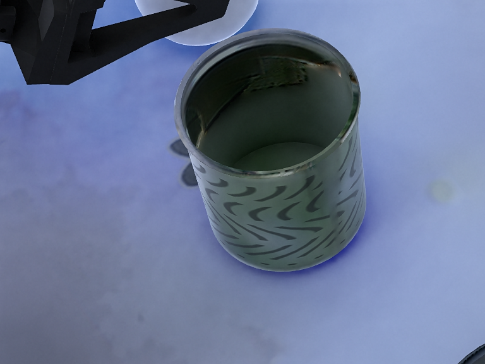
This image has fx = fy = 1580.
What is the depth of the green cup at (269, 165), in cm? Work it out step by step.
True size ≈ 10.3 cm
Endpoints: (262, 28), (276, 271)
Size in the image = √((276 − 262)² + (271 − 28)²) = 243 px
Depth = focal length × true size / size in the image = 1580 × 10.3 / 243 = 67.0 cm
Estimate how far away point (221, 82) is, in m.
0.67
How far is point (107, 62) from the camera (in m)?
0.67
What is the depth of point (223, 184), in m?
0.63
